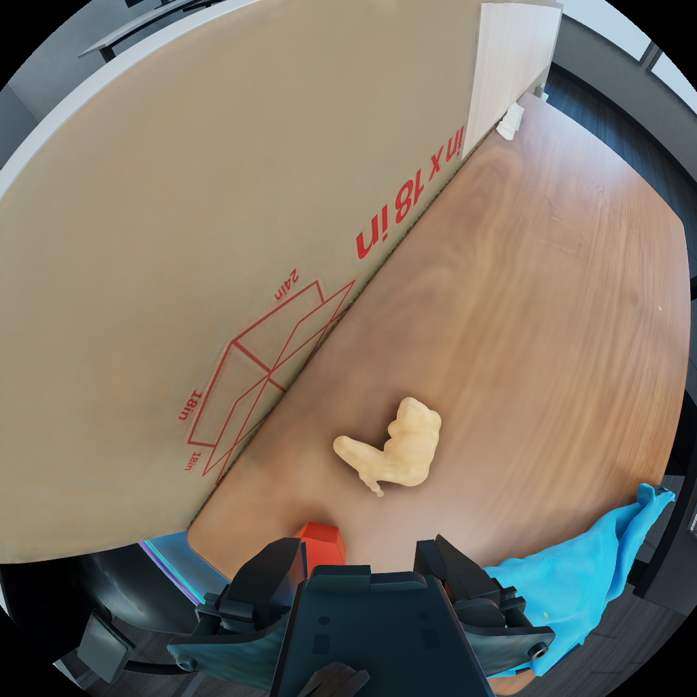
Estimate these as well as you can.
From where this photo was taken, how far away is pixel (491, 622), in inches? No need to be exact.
2 in or so.

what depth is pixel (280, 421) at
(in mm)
Approximately 174 mm.

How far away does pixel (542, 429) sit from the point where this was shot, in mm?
Somewhere near 169 mm.

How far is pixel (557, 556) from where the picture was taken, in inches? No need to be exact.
I'd say 5 in.

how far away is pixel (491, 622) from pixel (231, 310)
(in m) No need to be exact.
Estimated: 0.13 m.

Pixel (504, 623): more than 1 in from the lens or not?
Yes

